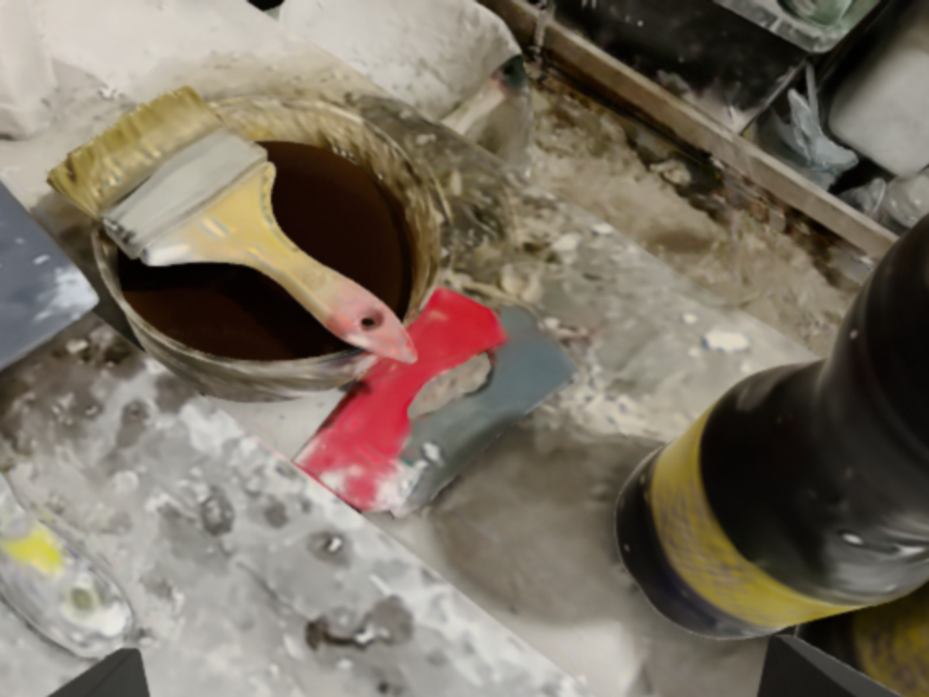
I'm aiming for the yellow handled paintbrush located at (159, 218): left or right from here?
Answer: Relative to my fingers, the yellow handled paintbrush located at (159, 218) is on my left.
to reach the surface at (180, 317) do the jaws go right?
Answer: nope
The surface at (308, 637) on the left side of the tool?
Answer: yep
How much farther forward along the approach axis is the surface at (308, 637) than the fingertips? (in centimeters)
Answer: Depth-wise, along the approach, the surface at (308, 637) lies in front of the fingers by 18.5 centimeters.
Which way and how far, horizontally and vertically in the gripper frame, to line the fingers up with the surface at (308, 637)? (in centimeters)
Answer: The alignment correction needed for the surface at (308, 637) in the gripper's frame is 5.1 centimeters left and 15.5 centimeters down.
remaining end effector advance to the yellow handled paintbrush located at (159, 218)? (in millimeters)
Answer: Along the gripper's pointing direction, the yellow handled paintbrush located at (159, 218) lies ahead of the fingertips by 302 millimeters.
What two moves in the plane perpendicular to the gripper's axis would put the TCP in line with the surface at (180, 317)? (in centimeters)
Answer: The in-plane displacement from the gripper axis to the surface at (180, 317) amounts to 13.0 centimeters left and 4.9 centimeters down.
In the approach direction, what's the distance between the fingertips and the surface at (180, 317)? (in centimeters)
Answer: The along-axis distance from the fingertips to the surface at (180, 317) works out to 30.6 centimeters.
